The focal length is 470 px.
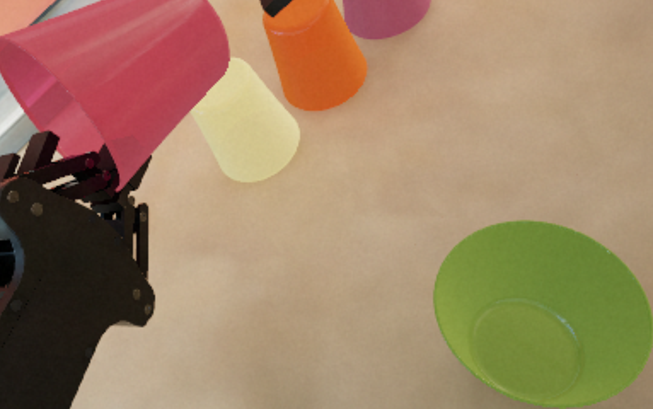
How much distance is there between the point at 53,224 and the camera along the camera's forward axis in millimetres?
155

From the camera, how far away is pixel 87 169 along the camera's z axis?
7.16 inches

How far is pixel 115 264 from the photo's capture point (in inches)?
7.15

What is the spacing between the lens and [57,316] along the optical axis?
0.503ft

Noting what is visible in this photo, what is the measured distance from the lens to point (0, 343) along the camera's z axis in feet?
0.438

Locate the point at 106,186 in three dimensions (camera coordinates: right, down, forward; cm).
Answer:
(-9.4, -0.7, 18.8)

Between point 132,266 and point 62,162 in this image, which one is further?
point 132,266

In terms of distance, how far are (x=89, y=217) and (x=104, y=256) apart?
0.017 meters

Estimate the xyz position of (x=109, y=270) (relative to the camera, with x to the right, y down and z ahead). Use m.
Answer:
(-0.087, 0.027, 0.179)

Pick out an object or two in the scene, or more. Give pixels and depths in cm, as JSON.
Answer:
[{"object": "crimson cup", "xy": [162, 51], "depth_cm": 17.5}, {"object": "green cup", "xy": [524, 304], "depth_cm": 28.9}, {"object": "yellow cup", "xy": [227, 123], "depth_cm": 32.6}]

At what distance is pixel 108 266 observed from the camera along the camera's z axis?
0.178m

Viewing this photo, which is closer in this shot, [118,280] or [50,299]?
[50,299]

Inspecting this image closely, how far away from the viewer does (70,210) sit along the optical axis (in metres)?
0.162

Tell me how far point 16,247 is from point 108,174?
5.3 cm

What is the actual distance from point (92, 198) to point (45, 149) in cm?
3.4

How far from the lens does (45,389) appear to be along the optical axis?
0.147m

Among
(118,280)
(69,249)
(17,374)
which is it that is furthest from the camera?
(118,280)
